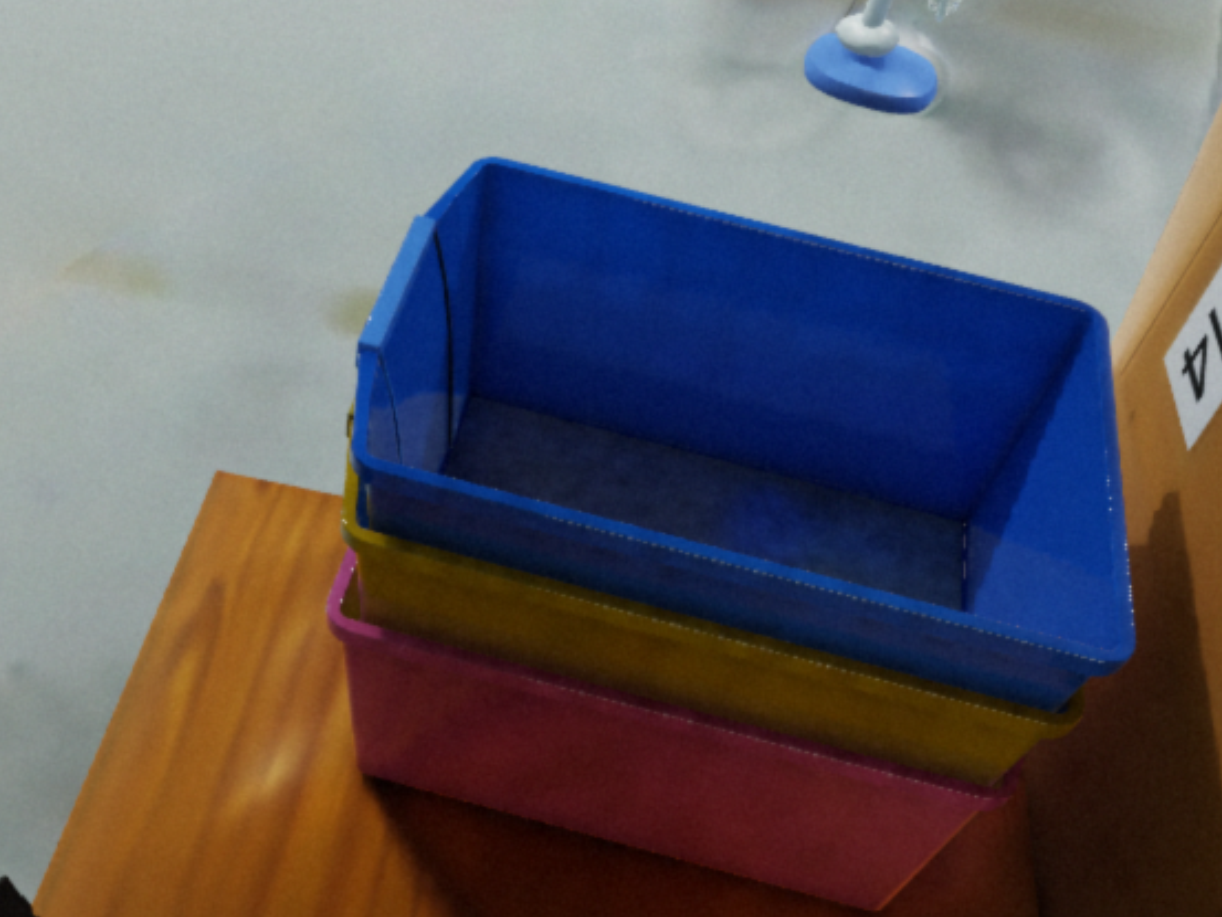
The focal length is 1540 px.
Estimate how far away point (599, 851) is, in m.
0.783
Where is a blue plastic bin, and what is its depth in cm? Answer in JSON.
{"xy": [582, 383], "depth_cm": 82.4}
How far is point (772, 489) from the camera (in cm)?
82.2
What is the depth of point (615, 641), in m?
0.657
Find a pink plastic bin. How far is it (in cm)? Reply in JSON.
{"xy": [752, 789], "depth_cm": 71.4}
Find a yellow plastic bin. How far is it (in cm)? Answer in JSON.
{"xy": [843, 686], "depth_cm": 64.0}
